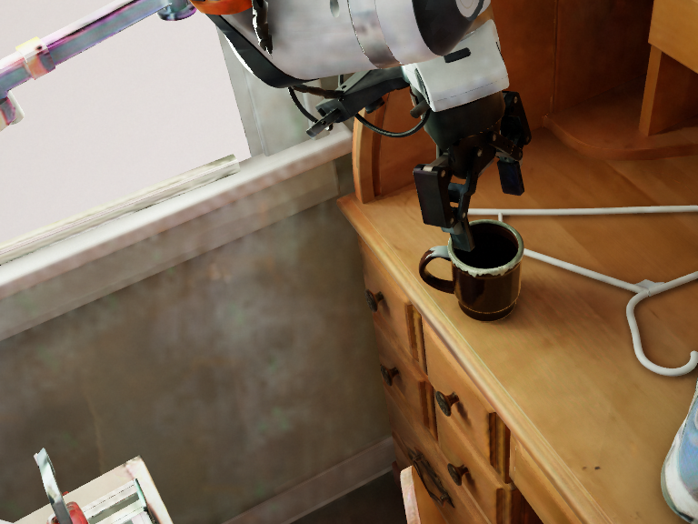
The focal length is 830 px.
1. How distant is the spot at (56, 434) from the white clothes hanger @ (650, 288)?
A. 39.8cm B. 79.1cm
B
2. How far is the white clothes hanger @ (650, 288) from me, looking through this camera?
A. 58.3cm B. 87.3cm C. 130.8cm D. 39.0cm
B
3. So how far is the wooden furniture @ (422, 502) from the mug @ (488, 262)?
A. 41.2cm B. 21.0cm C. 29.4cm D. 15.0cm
C
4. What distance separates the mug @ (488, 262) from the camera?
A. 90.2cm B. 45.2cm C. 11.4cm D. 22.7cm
A
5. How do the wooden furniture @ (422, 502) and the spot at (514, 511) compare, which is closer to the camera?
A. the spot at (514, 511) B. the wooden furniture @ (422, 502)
B
